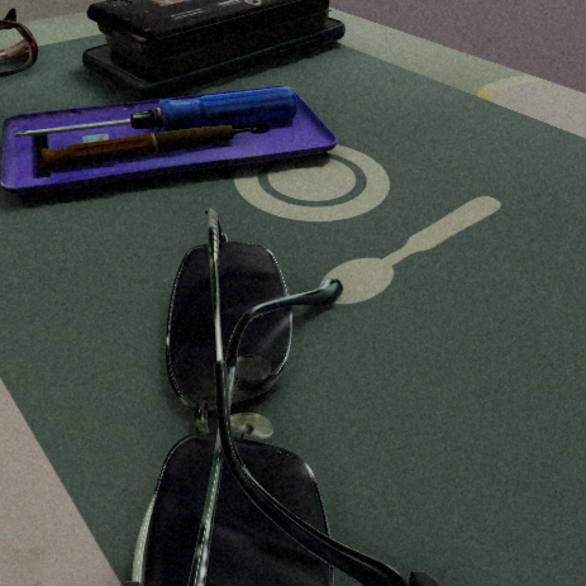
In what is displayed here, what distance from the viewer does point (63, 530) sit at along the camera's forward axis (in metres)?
0.12

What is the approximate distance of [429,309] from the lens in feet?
0.59

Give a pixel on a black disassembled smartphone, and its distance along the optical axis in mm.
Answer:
(215, 12), 302 mm

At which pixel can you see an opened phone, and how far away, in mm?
[305, 12], 341 mm

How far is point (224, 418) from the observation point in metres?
0.11

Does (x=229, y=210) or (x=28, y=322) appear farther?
(x=229, y=210)

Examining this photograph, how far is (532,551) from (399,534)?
30 millimetres

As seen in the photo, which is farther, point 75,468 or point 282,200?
point 282,200

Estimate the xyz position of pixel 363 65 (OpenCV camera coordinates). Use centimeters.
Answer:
(4.6, -14.9, 35.0)

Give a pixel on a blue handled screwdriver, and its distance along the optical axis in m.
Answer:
[266, 99], 0.265 m

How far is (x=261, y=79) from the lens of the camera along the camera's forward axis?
1.071 ft

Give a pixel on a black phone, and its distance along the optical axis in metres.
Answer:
(110, 70), 0.309 metres

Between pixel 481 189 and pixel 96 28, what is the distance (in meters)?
0.31

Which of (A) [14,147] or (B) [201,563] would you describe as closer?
(B) [201,563]

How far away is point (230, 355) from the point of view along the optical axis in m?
0.13

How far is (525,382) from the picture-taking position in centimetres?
15.6

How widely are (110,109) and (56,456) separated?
19.8 centimetres

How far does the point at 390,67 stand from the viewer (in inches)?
13.69

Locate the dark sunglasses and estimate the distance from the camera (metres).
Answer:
[230, 546], 0.112 metres

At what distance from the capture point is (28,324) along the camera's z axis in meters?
0.17

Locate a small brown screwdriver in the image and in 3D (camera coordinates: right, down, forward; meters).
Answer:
(129, 147), at (-0.073, -0.065, 0.238)

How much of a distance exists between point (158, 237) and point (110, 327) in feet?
0.16

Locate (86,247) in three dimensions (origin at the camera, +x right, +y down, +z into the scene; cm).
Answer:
(-7.7, -1.7, 19.8)
